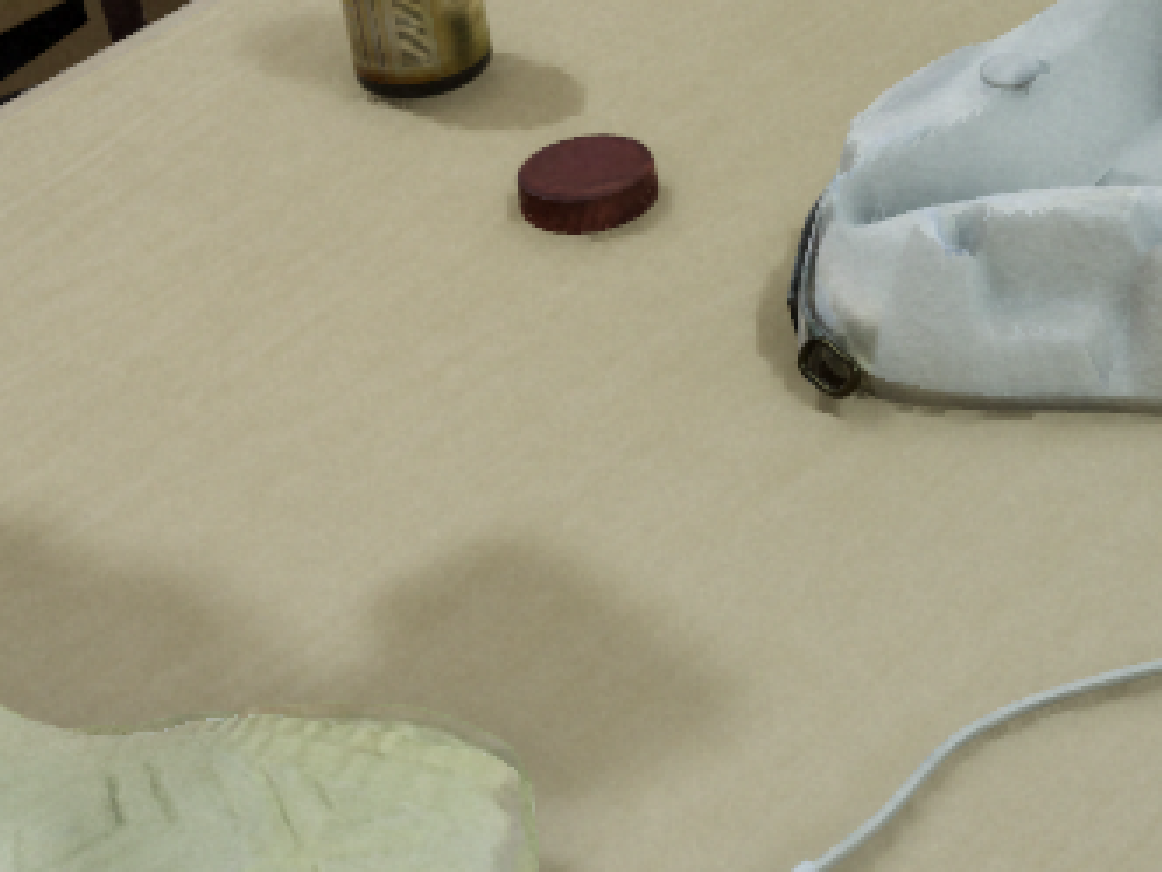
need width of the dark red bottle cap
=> 4.0 centimeters.
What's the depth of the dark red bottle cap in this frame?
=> 72.0 centimeters.
